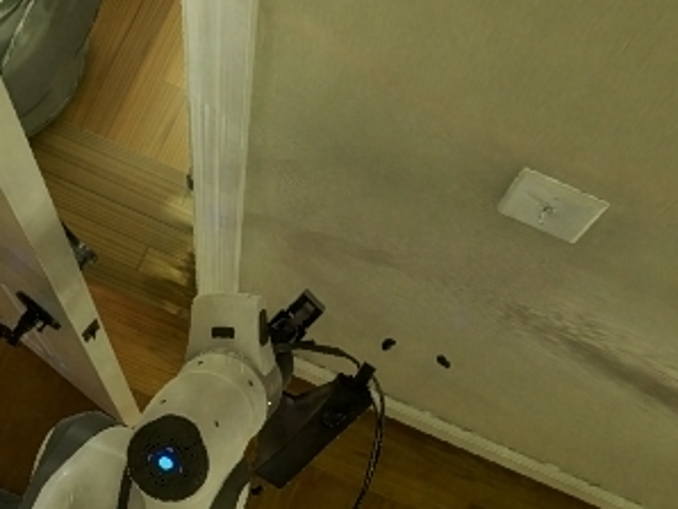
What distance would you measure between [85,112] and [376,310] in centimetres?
97.7

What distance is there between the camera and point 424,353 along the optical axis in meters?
2.024

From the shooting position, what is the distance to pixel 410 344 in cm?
200.6

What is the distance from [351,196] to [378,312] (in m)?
0.445

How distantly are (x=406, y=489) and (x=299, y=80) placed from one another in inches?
55.73

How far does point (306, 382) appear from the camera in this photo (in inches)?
100.69

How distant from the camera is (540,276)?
1.477 meters

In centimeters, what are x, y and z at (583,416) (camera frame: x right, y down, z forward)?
(35.3, 23.4, 199.1)

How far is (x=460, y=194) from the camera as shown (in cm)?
134.5

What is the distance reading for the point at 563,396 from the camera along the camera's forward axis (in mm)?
1927

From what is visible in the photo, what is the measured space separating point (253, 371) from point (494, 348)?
26.79 inches

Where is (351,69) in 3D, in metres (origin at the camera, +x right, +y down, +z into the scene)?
(0.011, -0.155, 1.174)

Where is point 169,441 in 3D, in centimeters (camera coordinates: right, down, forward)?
(-13.5, 15.0, 111.0)

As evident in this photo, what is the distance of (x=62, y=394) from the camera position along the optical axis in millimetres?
2514

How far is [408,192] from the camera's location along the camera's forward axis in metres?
1.400

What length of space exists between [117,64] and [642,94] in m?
1.810

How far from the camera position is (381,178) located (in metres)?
1.396

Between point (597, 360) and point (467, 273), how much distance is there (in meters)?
0.230
